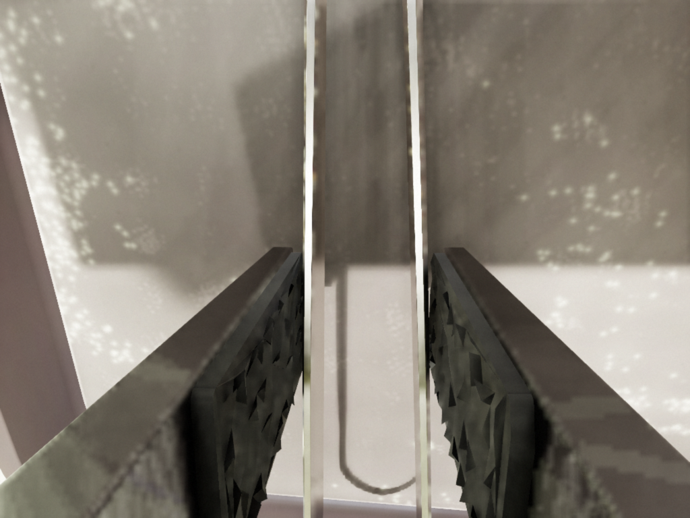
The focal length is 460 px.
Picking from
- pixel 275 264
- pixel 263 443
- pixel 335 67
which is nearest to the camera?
pixel 263 443

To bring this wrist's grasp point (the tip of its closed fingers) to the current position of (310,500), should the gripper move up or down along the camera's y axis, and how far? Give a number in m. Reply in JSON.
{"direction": "down", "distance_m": 0.035}

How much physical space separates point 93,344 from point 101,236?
36 mm

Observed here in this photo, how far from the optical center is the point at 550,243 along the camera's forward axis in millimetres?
114

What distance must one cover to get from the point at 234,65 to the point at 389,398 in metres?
0.100

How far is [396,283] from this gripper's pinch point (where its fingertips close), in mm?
32

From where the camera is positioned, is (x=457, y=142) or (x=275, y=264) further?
(x=457, y=142)

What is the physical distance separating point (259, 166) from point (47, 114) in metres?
0.049

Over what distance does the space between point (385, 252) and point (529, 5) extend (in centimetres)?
6.1

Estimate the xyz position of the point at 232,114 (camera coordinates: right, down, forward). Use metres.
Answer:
(-0.025, -0.032, 0.104)

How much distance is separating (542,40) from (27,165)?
120mm

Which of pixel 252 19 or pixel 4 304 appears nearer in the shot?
pixel 252 19

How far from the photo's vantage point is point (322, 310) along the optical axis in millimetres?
90

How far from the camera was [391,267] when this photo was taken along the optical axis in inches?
4.71

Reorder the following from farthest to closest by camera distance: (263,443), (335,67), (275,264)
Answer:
(335,67) > (275,264) > (263,443)

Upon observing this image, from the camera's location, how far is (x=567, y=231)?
0.113 metres

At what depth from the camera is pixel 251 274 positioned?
71 mm

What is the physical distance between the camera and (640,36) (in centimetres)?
9.3

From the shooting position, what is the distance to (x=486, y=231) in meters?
0.114

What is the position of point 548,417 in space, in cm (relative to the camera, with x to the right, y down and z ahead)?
(1.5, 1.2, 3.5)

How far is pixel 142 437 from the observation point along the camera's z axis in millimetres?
32

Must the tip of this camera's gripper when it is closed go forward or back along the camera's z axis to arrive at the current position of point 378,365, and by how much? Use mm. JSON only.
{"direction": "forward", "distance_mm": 43}

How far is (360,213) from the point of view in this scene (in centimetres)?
11.3

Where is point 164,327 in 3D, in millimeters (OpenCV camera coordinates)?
(-51, 19, 132)

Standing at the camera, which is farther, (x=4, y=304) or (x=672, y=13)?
(x=4, y=304)

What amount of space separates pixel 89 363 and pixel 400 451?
3.93 inches

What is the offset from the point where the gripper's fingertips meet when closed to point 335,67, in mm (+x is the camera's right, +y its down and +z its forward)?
(-6, -50, 8)
